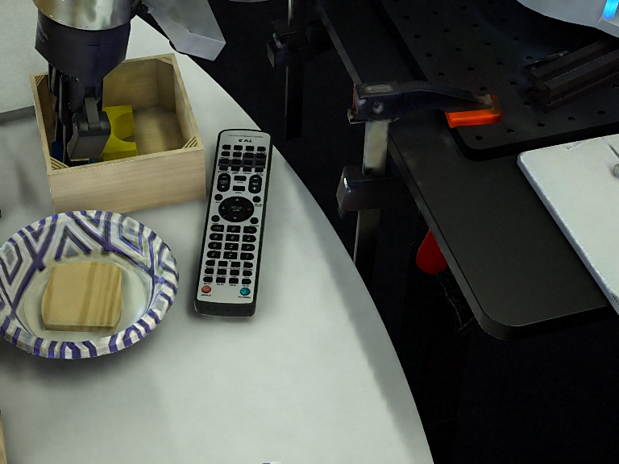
Depth of the tan block at (76, 286) from the viewer?
1: 4.411 m
2: 0.513 m
3: 1.051 m
4: 2.153 m
3
Given the remote control at (248, 197) and the surface at (602, 234), return the one farther from the camera.
1: the remote control at (248, 197)
2: the surface at (602, 234)
1
What's the straight distance from the remote control at (248, 197) over to the tan block at (76, 286)?
1: 0.288 m
2: 0.166 m
3: 0.096 m
2
is the surface at (258, 46) behind the surface at (155, 14) depth-wise
1: No
2: Yes
2
Let me check the distance from the surface at (212, 226) to the surface at (243, 355).
1: 0.123 m
2: 0.248 m
3: 0.061 m
4: 0.030 m
1
Camera-to-surface at (212, 226) range?
1: 1.841 m
2: 1.082 m
3: 3.133 m
2
Give the depth of the surface at (243, 355) relative to the camera.
1: 1.020 m
2: 0.545 m
1
Can you tell if the surface at (344, 332) is more than 0.5 m away from the camera?
1: Yes
2: No
1
